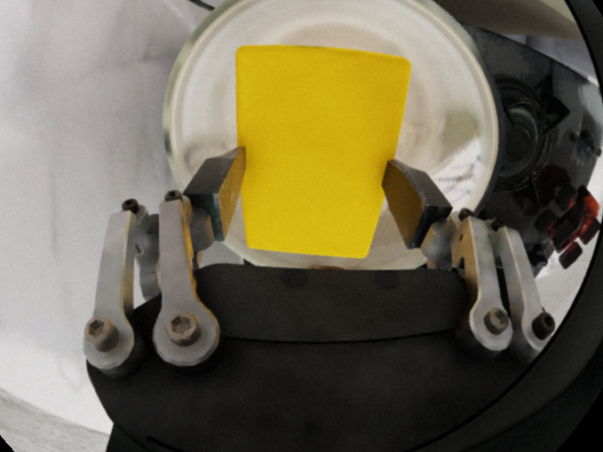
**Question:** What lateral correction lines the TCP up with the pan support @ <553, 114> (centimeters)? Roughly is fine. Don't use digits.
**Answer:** Right: twenty-eight centimetres.

